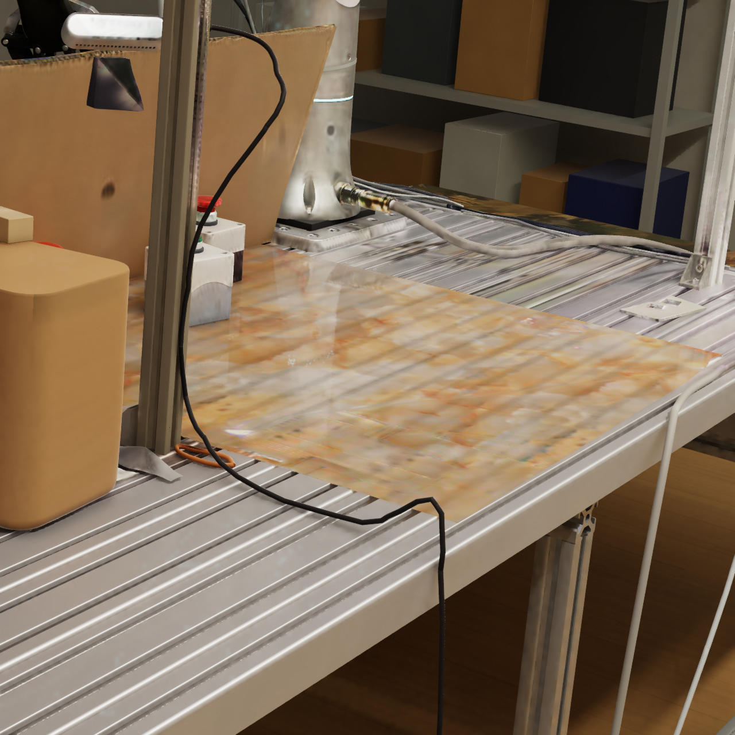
> Depth check: which is nearer the camera, the grey bent sheet @ (147, 460) or the grey mounting plate @ (660, 316)? Reply in plain English.
Of the grey bent sheet @ (147, 460) and the grey mounting plate @ (660, 316), the one in front from the camera's view is the grey bent sheet.
> Is point (560, 638) at less than 0.9 m from the camera? (yes/no)
no
> Compare point (217, 496) with point (274, 245): which one is closer to the camera? Reply in plain English.
In this photo, of point (217, 496) and point (274, 245), the one closer to the camera is point (217, 496).
> How far do you reckon the grey bent sheet @ (147, 460) is from point (424, 605)? Reply in plain English.
Taking depth into account, the grey bent sheet @ (147, 460) and point (424, 605) are 0.28 m apart.
> distance from camera to point (597, 364)? Reply in plain English.
Point (597, 364) sits 1.82 m from the camera.
> Is point (240, 113) or point (424, 605) the nearer one? Reply in plain English.
Of the two, point (240, 113) and point (424, 605), the one nearest the camera is point (424, 605).
> What depth does the camera see point (75, 147) at? Reply in plain English.
Point (75, 147) lies at roughly 1.78 m from the camera.
